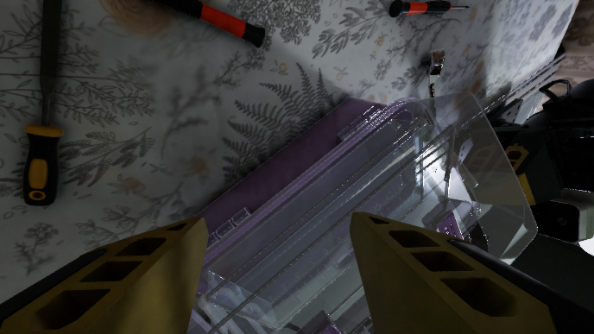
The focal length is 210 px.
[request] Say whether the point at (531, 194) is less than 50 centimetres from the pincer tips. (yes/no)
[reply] Yes
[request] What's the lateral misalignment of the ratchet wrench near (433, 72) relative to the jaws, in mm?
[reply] Right: 205 millimetres
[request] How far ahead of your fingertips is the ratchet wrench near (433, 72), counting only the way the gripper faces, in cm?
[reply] 23 centimetres
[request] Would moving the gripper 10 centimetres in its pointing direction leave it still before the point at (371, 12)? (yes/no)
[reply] Yes
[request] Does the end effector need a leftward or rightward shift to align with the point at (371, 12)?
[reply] Right
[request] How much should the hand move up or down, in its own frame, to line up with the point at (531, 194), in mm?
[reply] Down: 47 millimetres
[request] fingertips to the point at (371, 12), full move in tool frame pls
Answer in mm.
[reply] Right: 98 millimetres, up: 102 millimetres and forward: 196 millimetres
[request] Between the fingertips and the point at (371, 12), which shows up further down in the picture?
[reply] The fingertips
